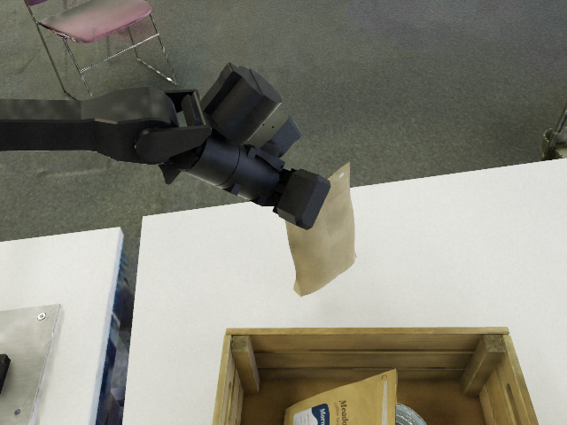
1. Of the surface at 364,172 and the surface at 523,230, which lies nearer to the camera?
the surface at 523,230
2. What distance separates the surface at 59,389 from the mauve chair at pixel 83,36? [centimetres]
193.9 cm
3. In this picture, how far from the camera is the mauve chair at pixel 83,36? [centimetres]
220.3 cm
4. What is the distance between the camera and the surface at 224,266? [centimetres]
85.8 cm
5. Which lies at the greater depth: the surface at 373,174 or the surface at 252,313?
the surface at 373,174
